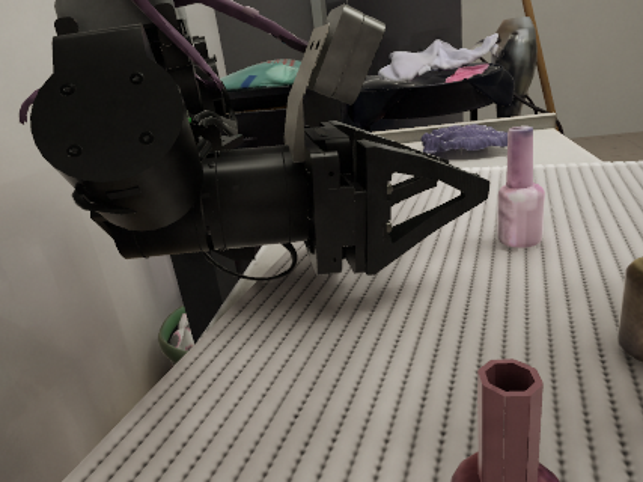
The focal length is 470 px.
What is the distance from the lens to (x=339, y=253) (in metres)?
0.243

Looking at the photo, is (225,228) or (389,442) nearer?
(389,442)

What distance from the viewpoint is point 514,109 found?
126.5 cm

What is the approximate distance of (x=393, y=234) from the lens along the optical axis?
0.858ft

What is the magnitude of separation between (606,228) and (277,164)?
0.220m

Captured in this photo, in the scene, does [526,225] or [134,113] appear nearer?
[134,113]

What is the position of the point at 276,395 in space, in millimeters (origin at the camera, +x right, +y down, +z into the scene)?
(-20, 67, 205)

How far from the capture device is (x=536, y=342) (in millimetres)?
218

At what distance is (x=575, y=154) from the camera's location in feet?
1.637

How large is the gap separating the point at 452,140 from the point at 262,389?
0.414 m

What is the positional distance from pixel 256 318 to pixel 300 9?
5.145ft

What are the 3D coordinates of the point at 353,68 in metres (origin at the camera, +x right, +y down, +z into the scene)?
(0.015, -0.084, 0.232)

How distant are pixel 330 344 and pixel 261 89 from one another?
1012 mm

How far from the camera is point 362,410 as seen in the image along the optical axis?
0.627 feet

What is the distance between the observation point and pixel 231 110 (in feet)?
1.004

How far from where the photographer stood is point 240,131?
1.196m

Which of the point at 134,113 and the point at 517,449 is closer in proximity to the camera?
the point at 517,449
